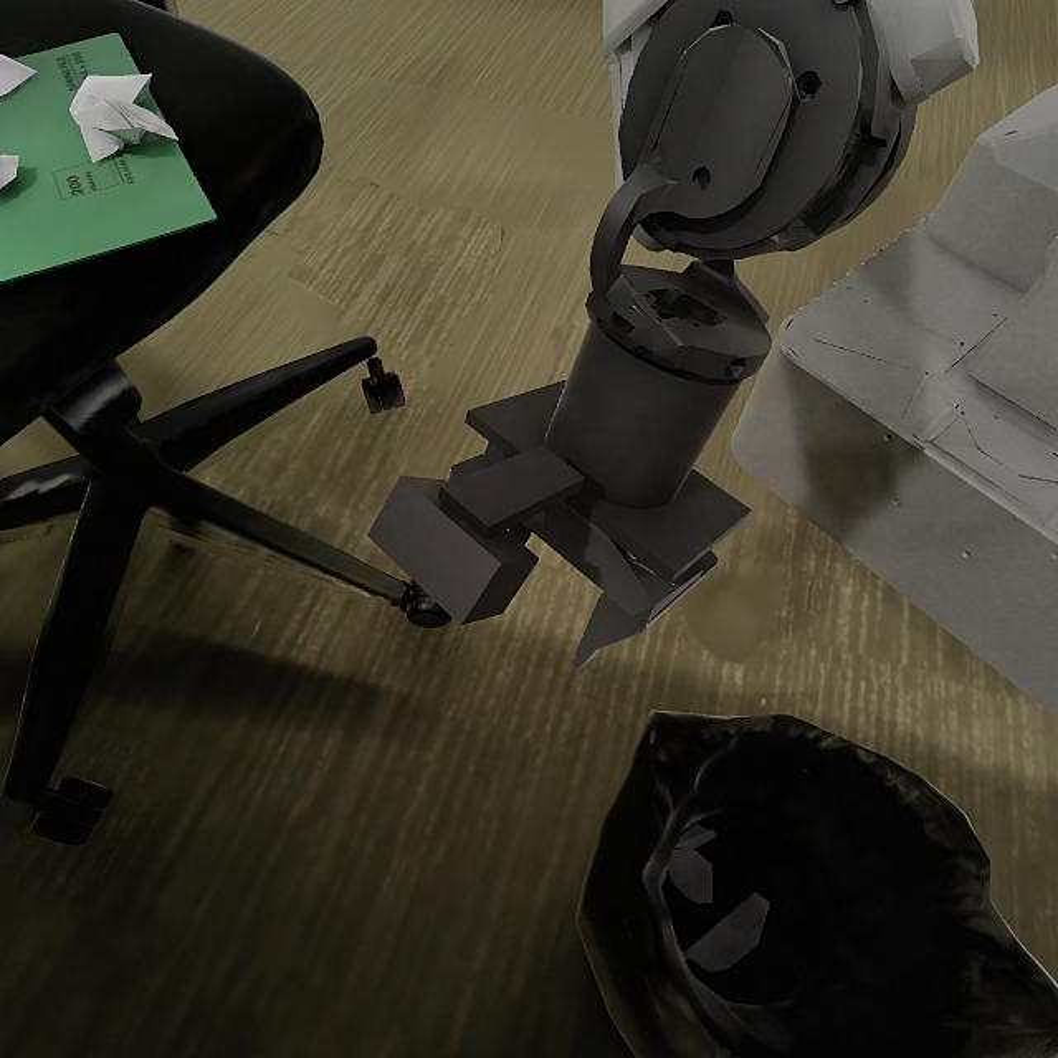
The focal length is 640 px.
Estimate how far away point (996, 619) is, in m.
0.651
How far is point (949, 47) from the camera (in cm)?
14.4
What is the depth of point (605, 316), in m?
0.192
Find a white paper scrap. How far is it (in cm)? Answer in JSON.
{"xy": [698, 888], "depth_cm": 58.6}
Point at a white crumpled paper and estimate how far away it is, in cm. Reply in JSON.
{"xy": [88, 114], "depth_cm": 37.4}
